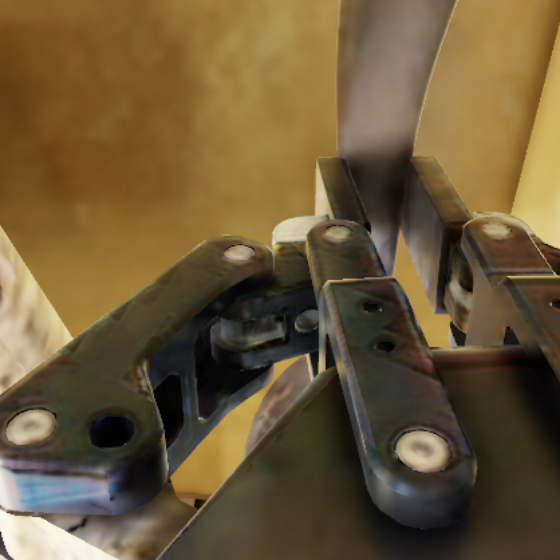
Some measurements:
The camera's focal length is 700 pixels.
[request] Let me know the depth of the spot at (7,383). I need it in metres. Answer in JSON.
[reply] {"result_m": 0.147}
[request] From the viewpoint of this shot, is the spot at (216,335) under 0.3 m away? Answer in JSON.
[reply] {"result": true}
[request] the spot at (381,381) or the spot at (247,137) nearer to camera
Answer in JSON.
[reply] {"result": "spot at (381,381)"}
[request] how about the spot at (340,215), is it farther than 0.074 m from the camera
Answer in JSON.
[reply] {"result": true}
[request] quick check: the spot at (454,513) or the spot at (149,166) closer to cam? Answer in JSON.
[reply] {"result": "spot at (454,513)"}
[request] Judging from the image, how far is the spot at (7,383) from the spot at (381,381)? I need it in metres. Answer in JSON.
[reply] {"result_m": 0.093}
